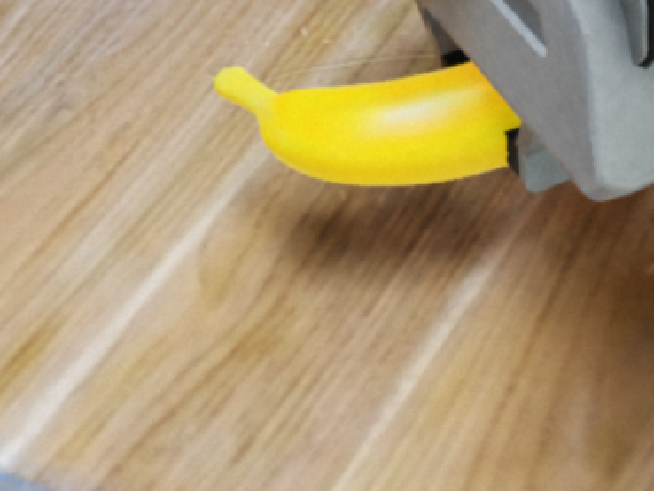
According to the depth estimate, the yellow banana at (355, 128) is 683 millimetres from the camera.
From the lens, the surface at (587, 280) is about 723 millimetres away.
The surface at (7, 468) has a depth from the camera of 696 millimetres.
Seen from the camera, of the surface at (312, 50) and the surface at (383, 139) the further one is the surface at (312, 50).
